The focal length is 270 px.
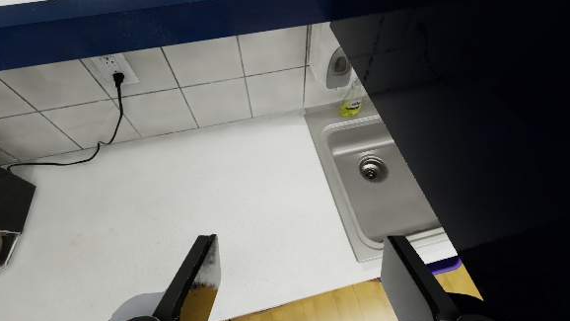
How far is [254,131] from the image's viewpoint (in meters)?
0.990

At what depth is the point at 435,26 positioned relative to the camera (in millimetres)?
180

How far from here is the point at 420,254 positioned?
2.490 ft

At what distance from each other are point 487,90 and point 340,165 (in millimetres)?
906

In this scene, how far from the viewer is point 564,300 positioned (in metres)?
0.140

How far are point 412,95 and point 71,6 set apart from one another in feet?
1.188

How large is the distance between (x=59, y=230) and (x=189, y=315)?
0.995 m

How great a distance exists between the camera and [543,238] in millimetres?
142

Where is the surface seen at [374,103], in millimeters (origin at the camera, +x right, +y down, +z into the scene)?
(99, -64, 293)

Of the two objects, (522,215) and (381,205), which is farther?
(381,205)

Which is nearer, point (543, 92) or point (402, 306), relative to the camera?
point (402, 306)

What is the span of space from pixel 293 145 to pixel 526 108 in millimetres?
827

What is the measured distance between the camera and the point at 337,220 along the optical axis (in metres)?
0.814

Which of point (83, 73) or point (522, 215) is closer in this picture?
point (522, 215)

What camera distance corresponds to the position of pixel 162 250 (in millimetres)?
784

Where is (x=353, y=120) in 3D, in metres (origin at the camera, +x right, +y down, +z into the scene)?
(0.261, -0.152, 1.004)

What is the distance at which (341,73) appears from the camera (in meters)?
0.774
